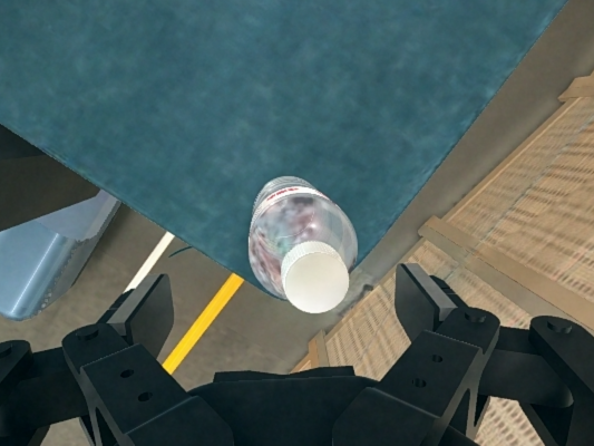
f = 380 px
Depth of the surface at column 390, row 300 from the viewer? [millimetres] Tell me briefly.

Roughly 1039 millimetres.

I'd like the distance from the camera to the surface at column 357, row 107. [millimetres] Tell me briefly.

It's roughly 365 millimetres from the lens.

depth check: the surface at column 290, row 439 vs the surface at column 525, row 173, which is farther
Tell me briefly.

Probably the surface at column 525, row 173.

Depth check: which is nearer the camera, the surface at column 448, row 443 or the surface at column 1, row 234? Tell me briefly.

the surface at column 448, row 443

Tell me the distance from the viewpoint to the surface at column 140, row 165. [millimetres] Tell me briefly.

The camera is 371 millimetres from the surface at column 140, row 165.

